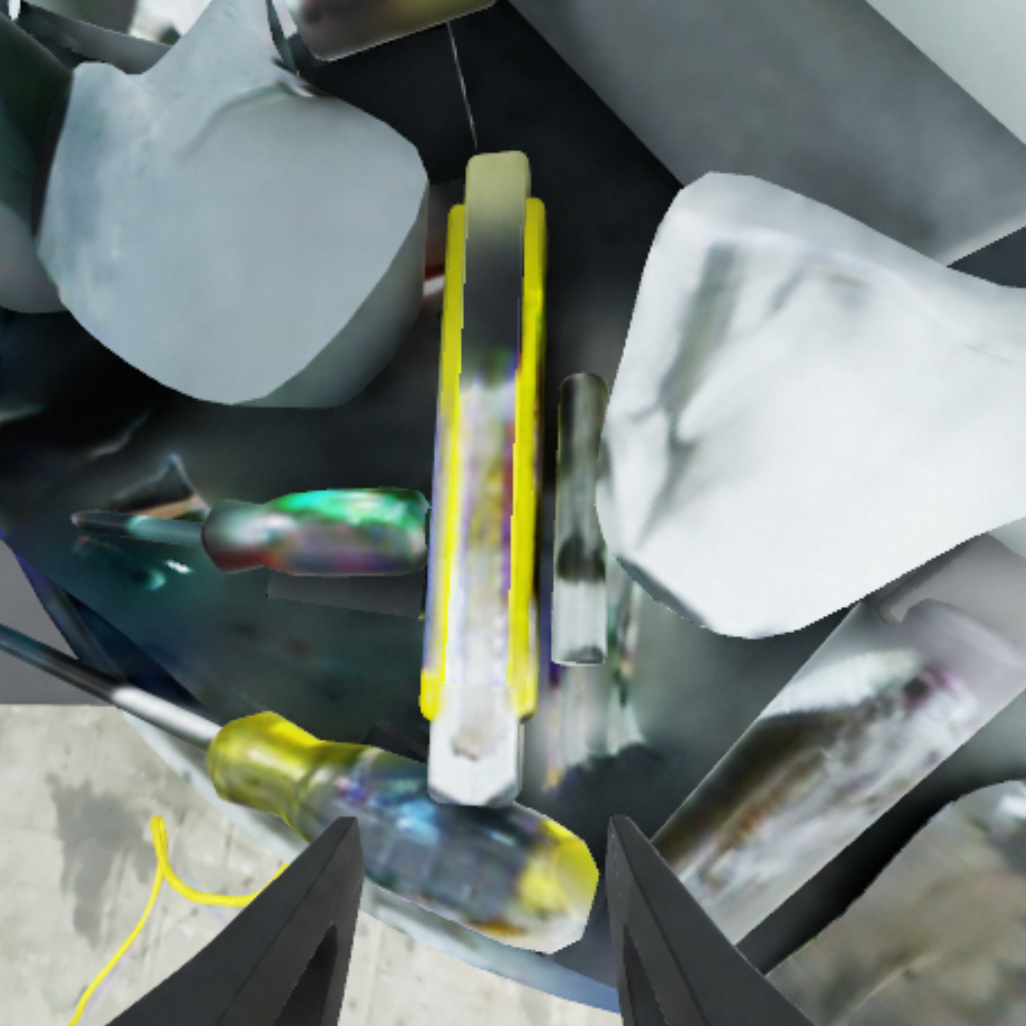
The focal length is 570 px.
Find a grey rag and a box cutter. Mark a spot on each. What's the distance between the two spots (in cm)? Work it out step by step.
Grey rag: pixel (318, 280), depth ≈ 12.6 cm
Box cutter: pixel (473, 502), depth ≈ 13.3 cm
Gap in the image plane ≈ 5.9 cm
Depth gap = 13.3 − 12.6 = 0.7 cm
Straight-line distance = √(gap in the image plane² + depth gap²) = √(5.9² + 0.7²) = 5.9 cm
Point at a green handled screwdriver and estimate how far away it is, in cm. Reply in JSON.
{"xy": [331, 527], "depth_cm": 14.6}
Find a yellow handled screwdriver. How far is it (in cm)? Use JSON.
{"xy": [482, 856], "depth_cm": 12.5}
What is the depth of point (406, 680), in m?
0.17
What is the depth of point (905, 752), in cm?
9.8
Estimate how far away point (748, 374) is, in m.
0.09
